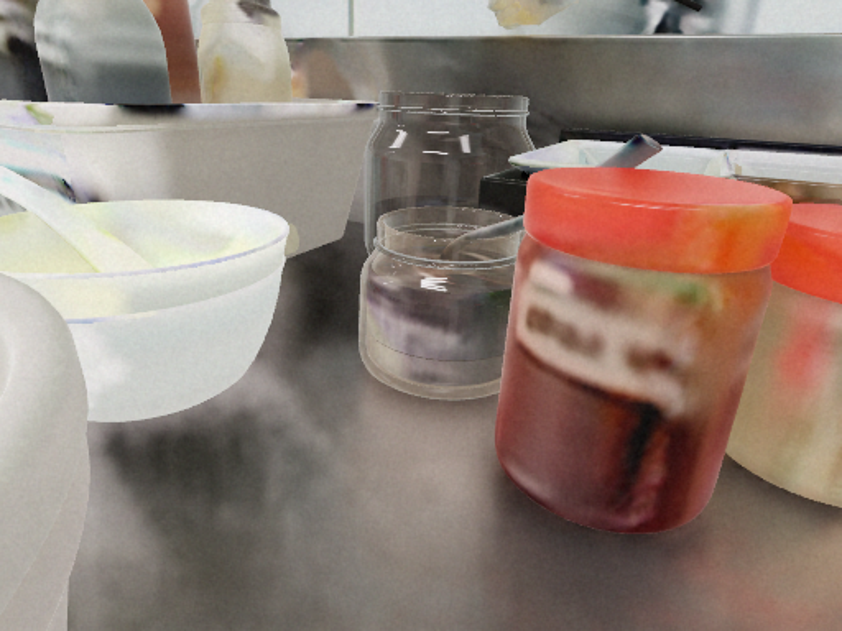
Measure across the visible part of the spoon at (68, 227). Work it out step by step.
Actual size ≈ 1.3 cm
Endpoints: (61, 237), (80, 212)
Size in the image = √((80 - 61)² + (237 - 212)²) = 31 px
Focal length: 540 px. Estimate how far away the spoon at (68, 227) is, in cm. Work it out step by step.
Distance = focal length × actual size / size in the image = 540 × 1.3 / 31 = 22.6 cm
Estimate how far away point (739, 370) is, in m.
0.129
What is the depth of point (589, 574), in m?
0.131
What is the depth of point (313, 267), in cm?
34.6
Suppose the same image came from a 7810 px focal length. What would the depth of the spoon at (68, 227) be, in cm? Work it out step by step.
Distance = focal length × actual size / size in the image = 7810 × 1.3 / 31 = 327.5 cm
